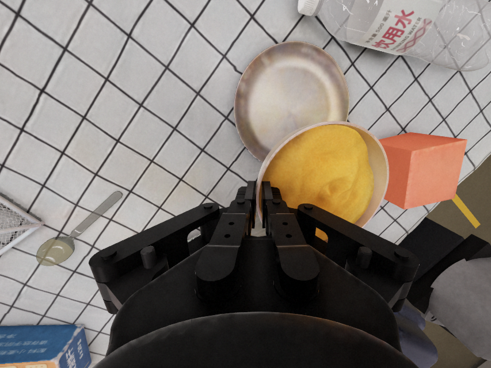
For the jaws to reach the wire mesh basket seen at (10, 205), they need to travel 10.7 inches to the left, 1.3 inches down and 2.1 inches forward.
For the jaws to reach the spoon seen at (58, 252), they need to travel 9.9 inches to the left, 4.1 inches down and 2.3 inches forward.
Distance from the claw tips to the orange red cube is estimated at 7.1 inches.
